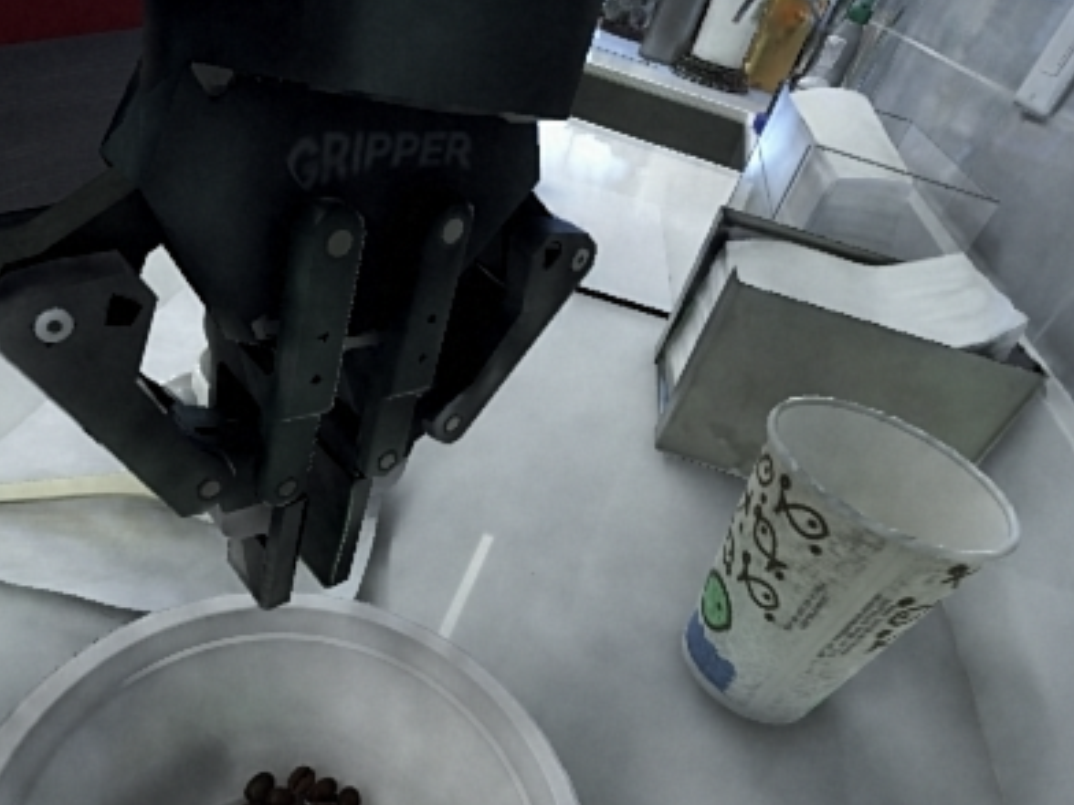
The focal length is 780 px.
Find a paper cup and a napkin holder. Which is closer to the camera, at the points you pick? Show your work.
Paper cup: pixel (776, 631), depth ≈ 29.0 cm
Napkin holder: pixel (724, 401), depth ≈ 44.4 cm
Comparison: 29.0 < 44.4
Answer: paper cup
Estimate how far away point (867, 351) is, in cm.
41.0
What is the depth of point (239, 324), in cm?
14.0
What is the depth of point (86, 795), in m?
0.21
